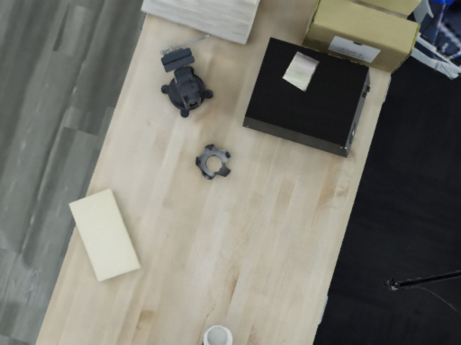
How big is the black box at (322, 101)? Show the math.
True size ≈ 34.4 cm
Opposite edges: (255, 81), (361, 113)
Size in pixels = √((361 - 255)² + (113 - 81)²) = 111 px
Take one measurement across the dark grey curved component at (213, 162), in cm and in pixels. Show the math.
True size ≈ 11.0 cm
Opposite edges: (213, 143), (213, 178)
Size in pixels = 178 - 143 = 35 px
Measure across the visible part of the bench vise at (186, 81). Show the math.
True size ≈ 22.8 cm
Opposite edges: (184, 43), (188, 115)
Size in pixels = √((188 - 184)² + (115 - 43)²) = 72 px
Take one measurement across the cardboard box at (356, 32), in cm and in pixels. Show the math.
True size ≈ 31.4 cm
Opposite edges: (309, 18), (412, 50)
Size in pixels = √((412 - 309)² + (50 - 18)²) = 108 px
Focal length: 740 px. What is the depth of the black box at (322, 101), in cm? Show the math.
Depth = focal length · true size / size in pixels = 740 · 34.4 / 111 = 229.3 cm
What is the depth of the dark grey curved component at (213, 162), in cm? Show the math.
Depth = focal length · true size / size in pixels = 740 · 11.0 / 35 = 232.6 cm
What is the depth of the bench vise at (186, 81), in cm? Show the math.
Depth = focal length · true size / size in pixels = 740 · 22.8 / 72 = 234.3 cm
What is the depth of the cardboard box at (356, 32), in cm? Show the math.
Depth = focal length · true size / size in pixels = 740 · 31.4 / 108 = 215.1 cm
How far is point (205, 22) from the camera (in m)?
2.349
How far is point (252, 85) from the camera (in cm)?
236.9
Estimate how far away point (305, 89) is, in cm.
222.0
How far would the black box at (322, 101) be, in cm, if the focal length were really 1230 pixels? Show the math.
Depth = focal length · true size / size in pixels = 1230 · 34.4 / 111 = 381.2 cm
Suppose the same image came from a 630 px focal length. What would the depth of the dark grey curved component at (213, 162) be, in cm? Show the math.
Depth = focal length · true size / size in pixels = 630 · 11.0 / 35 = 198.0 cm
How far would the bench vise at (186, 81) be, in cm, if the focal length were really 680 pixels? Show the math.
Depth = focal length · true size / size in pixels = 680 · 22.8 / 72 = 215.3 cm
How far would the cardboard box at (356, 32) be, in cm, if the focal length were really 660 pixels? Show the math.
Depth = focal length · true size / size in pixels = 660 · 31.4 / 108 = 191.9 cm
